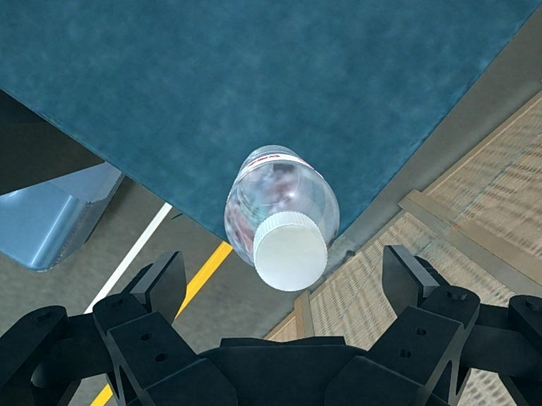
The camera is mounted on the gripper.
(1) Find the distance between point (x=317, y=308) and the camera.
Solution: Around 106.7 cm
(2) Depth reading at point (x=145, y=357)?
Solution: Around 7.1 cm
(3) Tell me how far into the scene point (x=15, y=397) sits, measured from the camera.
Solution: Around 7.5 cm
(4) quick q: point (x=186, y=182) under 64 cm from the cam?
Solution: Yes
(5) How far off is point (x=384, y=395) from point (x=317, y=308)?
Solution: Around 106.3 cm
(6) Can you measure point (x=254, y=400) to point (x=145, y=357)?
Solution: Around 2.4 cm
